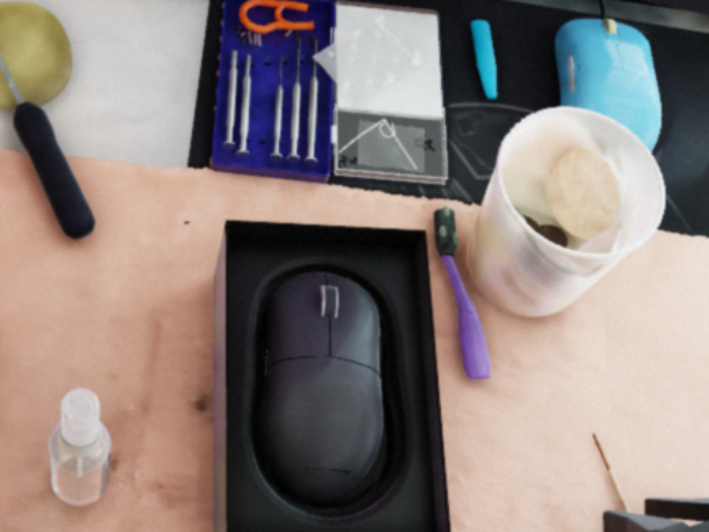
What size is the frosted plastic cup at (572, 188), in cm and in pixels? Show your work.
Actual size ≈ 12.2 cm
Endpoints: (470, 273), (636, 136)
Apparent size = sqrt((636 - 470)^2 + (273 - 136)^2) = 215 px
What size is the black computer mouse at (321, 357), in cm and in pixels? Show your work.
Actual size ≈ 12.4 cm
Endpoints: (321, 272), (321, 502)
Apparent size = 502 - 272 = 230 px
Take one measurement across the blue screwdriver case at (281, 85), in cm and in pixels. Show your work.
Actual size ≈ 7.3 cm
Endpoints: (216, 80), (333, 89)
Apparent size = sqrt((333 - 216)^2 + (89 - 80)^2) = 117 px
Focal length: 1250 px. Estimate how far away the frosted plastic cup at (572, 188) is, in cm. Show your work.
Depth = focal length * actual size / apparent size = 1250 * 12.2 / 215 = 70.9 cm
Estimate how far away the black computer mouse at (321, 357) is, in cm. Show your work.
Depth = focal length * actual size / apparent size = 1250 * 12.4 / 230 = 67.4 cm
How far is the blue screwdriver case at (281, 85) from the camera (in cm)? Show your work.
Depth = focal length * actual size / apparent size = 1250 * 7.3 / 117 = 78.0 cm
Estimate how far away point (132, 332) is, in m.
0.70
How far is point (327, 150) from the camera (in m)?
0.77
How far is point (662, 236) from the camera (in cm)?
78.1
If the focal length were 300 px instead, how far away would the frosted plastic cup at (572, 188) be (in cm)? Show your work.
Depth = focal length * actual size / apparent size = 300 * 12.2 / 215 = 17.0 cm
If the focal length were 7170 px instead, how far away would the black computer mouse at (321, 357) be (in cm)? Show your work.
Depth = focal length * actual size / apparent size = 7170 * 12.4 / 230 = 386.6 cm
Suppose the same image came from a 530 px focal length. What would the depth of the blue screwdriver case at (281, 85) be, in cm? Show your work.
Depth = focal length * actual size / apparent size = 530 * 7.3 / 117 = 33.1 cm
